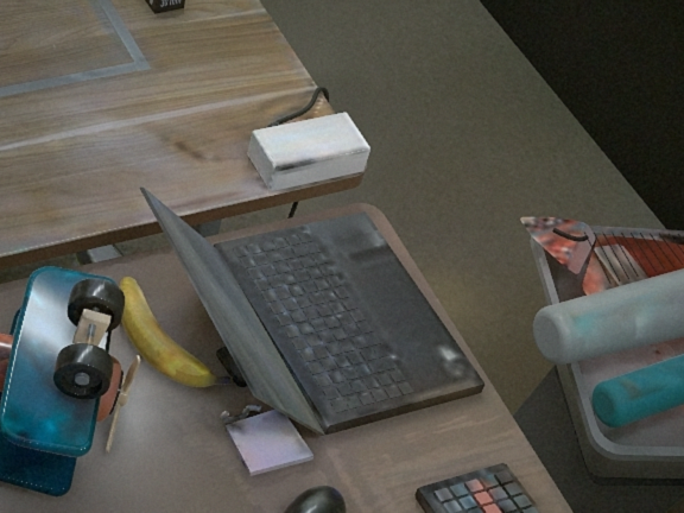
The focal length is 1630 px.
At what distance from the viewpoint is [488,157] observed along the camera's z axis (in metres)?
3.521

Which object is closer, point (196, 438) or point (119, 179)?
point (196, 438)

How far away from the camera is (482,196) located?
11.261 feet

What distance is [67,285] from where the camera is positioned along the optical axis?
182.3 centimetres

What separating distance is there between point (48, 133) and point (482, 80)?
1798 mm

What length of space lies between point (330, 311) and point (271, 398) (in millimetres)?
270

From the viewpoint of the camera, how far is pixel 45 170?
6.600ft

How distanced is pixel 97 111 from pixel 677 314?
1012mm

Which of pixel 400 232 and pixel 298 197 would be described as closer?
pixel 298 197

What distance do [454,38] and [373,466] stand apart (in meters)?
2.085

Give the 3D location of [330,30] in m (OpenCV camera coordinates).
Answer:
(-0.026, -0.516, 3.713)

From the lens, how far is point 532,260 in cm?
333.0

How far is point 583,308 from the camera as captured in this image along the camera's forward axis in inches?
99.45

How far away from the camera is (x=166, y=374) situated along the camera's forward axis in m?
1.869

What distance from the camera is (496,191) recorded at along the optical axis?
3451mm

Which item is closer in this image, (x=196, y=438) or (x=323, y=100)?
(x=196, y=438)

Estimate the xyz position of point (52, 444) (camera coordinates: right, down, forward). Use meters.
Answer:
(-0.297, 0.194, 1.675)

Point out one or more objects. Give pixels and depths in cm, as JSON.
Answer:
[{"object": "toy airplane", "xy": [27, 444], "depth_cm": 167.0}, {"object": "toy banana", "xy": [135, 327], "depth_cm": 188.0}, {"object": "white power outlet box", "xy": [310, 156], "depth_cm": 205.6}, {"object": "black laptop", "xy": [355, 336], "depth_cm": 195.1}]
